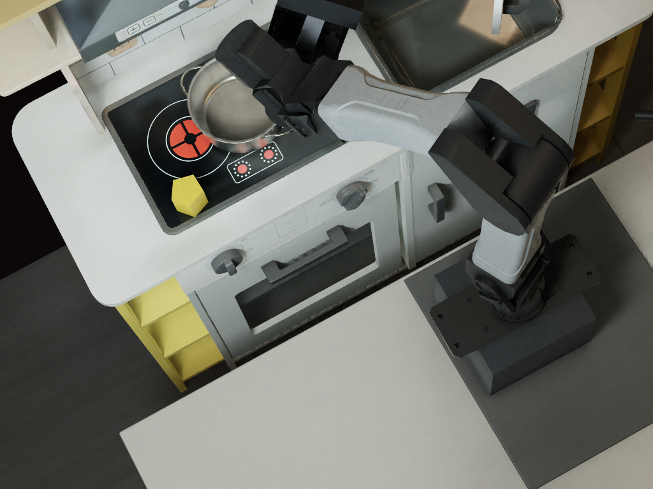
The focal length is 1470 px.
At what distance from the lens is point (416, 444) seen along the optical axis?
5.983ft

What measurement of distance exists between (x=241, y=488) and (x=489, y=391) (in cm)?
32.9

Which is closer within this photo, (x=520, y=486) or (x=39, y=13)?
(x=39, y=13)

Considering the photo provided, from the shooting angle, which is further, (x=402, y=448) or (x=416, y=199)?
(x=416, y=199)

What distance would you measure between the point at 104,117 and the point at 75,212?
0.129m

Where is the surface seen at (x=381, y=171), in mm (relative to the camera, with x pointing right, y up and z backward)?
(70, 93, -1877)

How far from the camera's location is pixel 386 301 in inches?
74.21

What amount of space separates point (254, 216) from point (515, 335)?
0.348 metres

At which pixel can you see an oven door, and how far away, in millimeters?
(310, 287), 2180 millimeters

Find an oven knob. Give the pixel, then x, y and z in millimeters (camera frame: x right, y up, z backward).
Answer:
[351, 191], at (31, 67, -1852)

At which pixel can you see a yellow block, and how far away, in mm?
(185, 195), 1771 mm

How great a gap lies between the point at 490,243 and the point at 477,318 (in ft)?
0.685

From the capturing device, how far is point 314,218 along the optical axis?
1.901 meters

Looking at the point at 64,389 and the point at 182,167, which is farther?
the point at 64,389

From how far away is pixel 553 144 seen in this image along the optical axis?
1378 mm

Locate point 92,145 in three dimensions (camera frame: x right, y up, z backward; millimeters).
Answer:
(-294, 124, -1849)

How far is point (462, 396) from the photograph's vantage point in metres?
1.838

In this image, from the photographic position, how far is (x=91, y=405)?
2316 mm

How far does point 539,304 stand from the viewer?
1730 mm

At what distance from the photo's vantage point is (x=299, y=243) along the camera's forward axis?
195.6 centimetres
